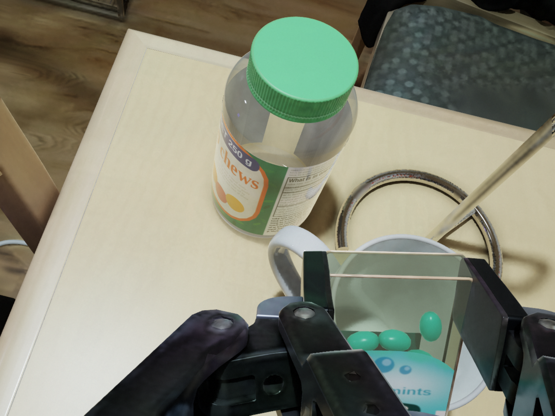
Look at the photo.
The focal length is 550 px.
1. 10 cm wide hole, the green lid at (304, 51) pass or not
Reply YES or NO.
YES.
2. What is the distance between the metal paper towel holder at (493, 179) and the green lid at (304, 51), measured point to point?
12.7 cm.
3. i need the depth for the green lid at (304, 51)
29.0 cm.
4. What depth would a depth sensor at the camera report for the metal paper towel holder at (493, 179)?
30.7 cm.
